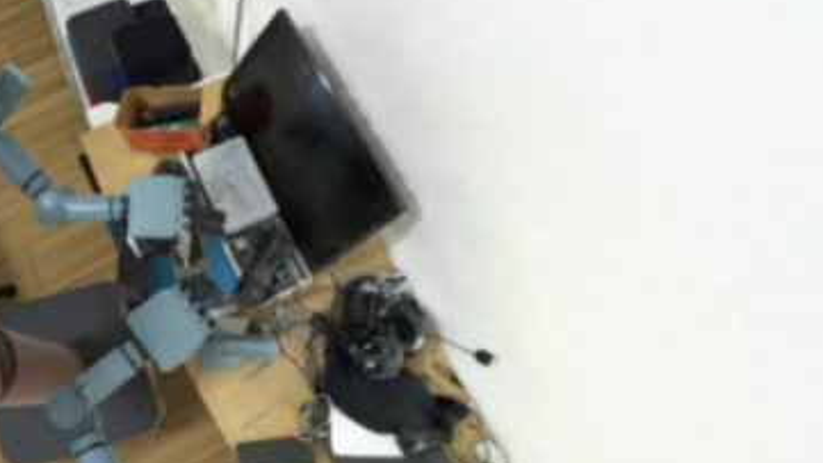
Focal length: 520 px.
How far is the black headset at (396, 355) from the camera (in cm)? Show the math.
Real size ≈ 14.0 cm
Endpoints: (381, 378), (421, 319)
Size in pixels = √((421 - 381)² + (378 - 319)²) = 71 px
Depth = focal length · real size / size in pixels = 520 · 14.0 / 71 = 102.5 cm
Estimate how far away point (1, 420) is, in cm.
114.8
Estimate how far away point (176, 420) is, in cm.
157.8
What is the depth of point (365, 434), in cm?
99.0
